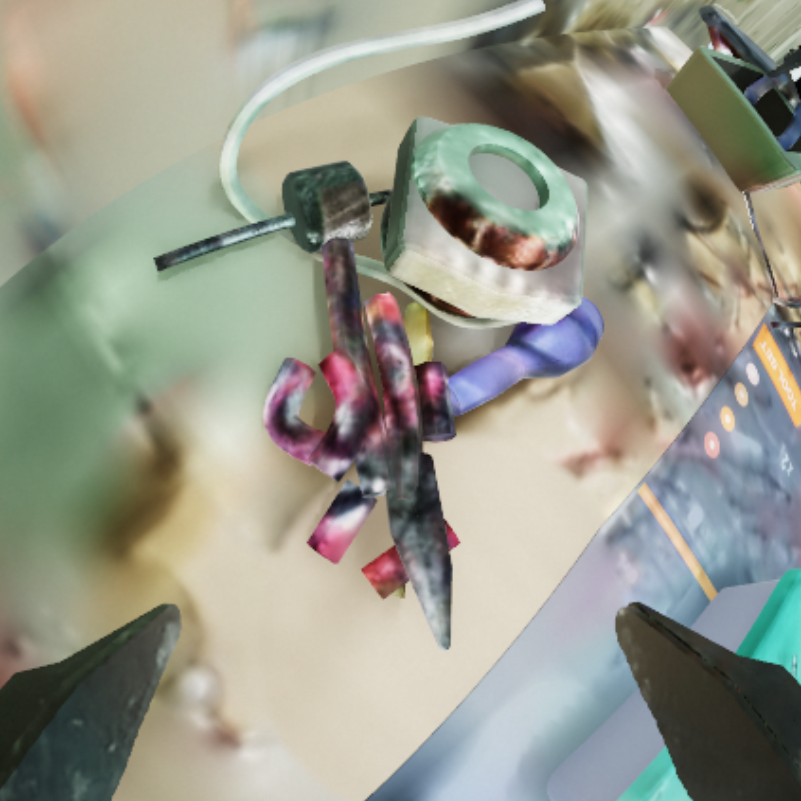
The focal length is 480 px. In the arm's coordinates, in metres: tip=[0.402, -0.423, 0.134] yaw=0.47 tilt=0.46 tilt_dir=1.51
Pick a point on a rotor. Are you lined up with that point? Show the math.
Rotor: pixel (341, 190)
Where the gripper would land: (337, 563)
Offset right in the picture: about -0.006 m
Offset up in the picture: about 0.143 m
Picture right, in the arm's axes = (cos(yaw), sin(yaw)) = (cos(0.47), sin(0.47)) = (0.892, 0.453)
Picture up, in the arm's axes = (-sin(yaw), cos(yaw)) = (-0.453, 0.892)
Move = offset right * picture right + offset up * picture up = -0.006 * (0.892, 0.453) + 0.143 * (-0.453, 0.892) = (-0.070, 0.125) m
New position = tip + move = (0.402, -0.423) + (-0.070, 0.125) = (0.332, -0.298) m
Distance to move = sqrt((-0.070)^2 + 0.125^2) = 0.143 m
Lined up (within 0.02 m)? 0.143 >= 0.02, so no
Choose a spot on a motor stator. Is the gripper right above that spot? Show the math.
Motor stator: pixel (474, 247)
Where the gripper would land: (337, 563)
Offset right in the picture: about 0.036 m
Offset up in the picture: about 0.106 m
Picture right, in the arm's axes = (cos(yaw), sin(yaw)) = (cos(0.47), sin(0.47)) = (0.892, 0.453)
Picture up, in the arm's axes = (-sin(yaw), cos(yaw)) = (-0.453, 0.892)
Move = offset right * picture right + offset up * picture up = 0.036 * (0.892, 0.453) + 0.106 * (-0.453, 0.892) = (-0.016, 0.111) m
New position = tip + move = (0.402, -0.423) + (-0.016, 0.111) = (0.386, -0.312) m
Distance to move = sqrt((-0.016)^2 + 0.111^2) = 0.112 m
Lined up (within 0.02 m)? 0.112 >= 0.02, so no
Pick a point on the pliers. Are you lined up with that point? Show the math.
Pliers: pixel (408, 491)
Where the gripper would land: (337, 563)
Offset right in the picture: about 0.019 m
Offset up in the picture: about 0.027 m
Picture right, in the arm's axes = (cos(yaw), sin(yaw)) = (cos(0.47), sin(0.47)) = (0.892, 0.453)
Picture up, in the arm's axes = (-sin(yaw), cos(yaw)) = (-0.453, 0.892)
Move = offset right * picture right + offset up * picture up = 0.019 * (0.892, 0.453) + 0.027 * (-0.453, 0.892) = (0.005, 0.033) m
New position = tip + move = (0.402, -0.423) + (0.005, 0.033) = (0.407, -0.390) m
Distance to move = sqrt(0.005^2 + 0.033^2) = 0.033 m
Lined up (within 0.02 m)? 0.033 >= 0.02, so no
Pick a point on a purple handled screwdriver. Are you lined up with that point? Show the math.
Purple handled screwdriver: pixel (519, 351)
Where the gripper would land: (337, 563)
Offset right in the picture: about 0.072 m
Offset up in the picture: about 0.086 m
Picture right, in the arm's axes = (cos(yaw), sin(yaw)) = (cos(0.47), sin(0.47)) = (0.892, 0.453)
Picture up, in the arm's axes = (-sin(yaw), cos(yaw)) = (-0.453, 0.892)
Move = offset right * picture right + offset up * picture up = 0.072 * (0.892, 0.453) + 0.086 * (-0.453, 0.892) = (0.025, 0.109) m
New position = tip + move = (0.402, -0.423) + (0.025, 0.109) = (0.427, -0.314) m
Distance to move = sqrt(0.025^2 + 0.109^2) = 0.112 m
Lined up (within 0.02 m)? 0.112 >= 0.02, so no
